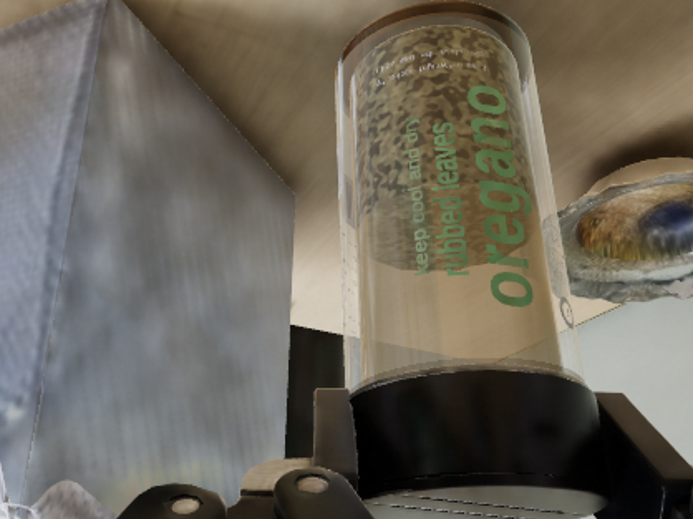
the spice jar at (403, 153) left or right of hand: Left.
the small dish at (615, 227) vertical alignment error from the gripper's centerline, hand camera: Up: 1.5 cm.
gripper line to the spice jar at (403, 153), vertical (wrist cam): Up: 5.5 cm.
gripper approach offset of the small dish at (615, 227): 13.9 cm.
fingers to the spice jar at (403, 153) forward along the tool axis: 1.2 cm.
fingertip-to-small dish at (615, 227) lateral offset: Right: 8.0 cm.
